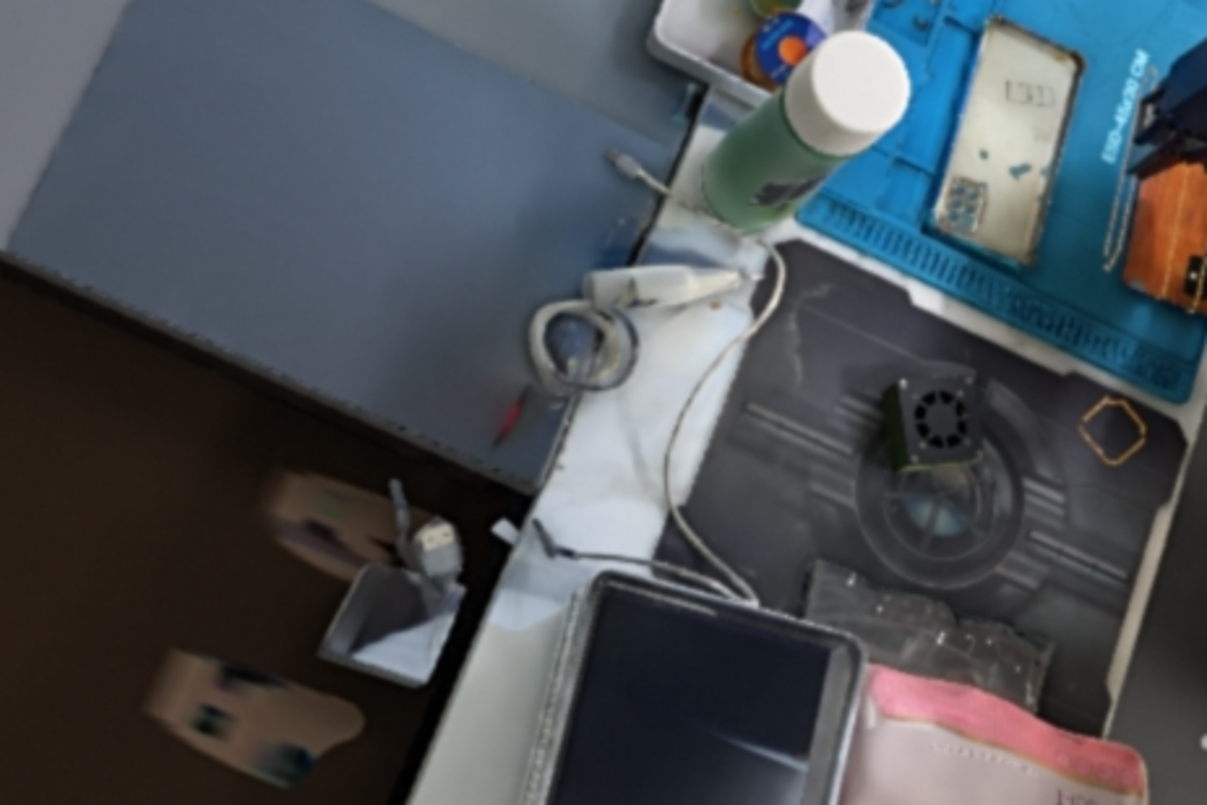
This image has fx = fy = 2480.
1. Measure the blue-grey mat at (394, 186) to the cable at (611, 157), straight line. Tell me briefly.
That's roughly 0.14 metres.
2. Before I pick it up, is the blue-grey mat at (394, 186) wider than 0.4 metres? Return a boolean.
false
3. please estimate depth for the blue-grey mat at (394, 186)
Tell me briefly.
Close to 1.53 metres.
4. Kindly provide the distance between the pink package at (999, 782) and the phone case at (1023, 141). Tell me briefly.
I get 0.46 metres.
